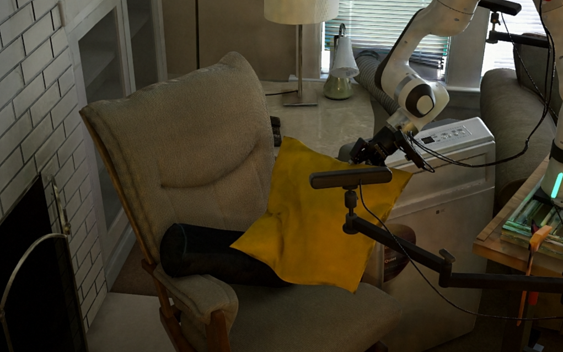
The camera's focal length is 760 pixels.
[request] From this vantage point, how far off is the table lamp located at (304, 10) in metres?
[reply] about 2.92 m
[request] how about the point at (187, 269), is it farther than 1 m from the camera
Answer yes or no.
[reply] yes
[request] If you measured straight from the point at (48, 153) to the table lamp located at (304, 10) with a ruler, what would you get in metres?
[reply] about 1.13 m
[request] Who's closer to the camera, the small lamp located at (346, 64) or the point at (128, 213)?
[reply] the point at (128, 213)
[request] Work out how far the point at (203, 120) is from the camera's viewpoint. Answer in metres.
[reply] about 2.34 m
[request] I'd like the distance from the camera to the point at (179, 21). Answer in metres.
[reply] about 3.56 m
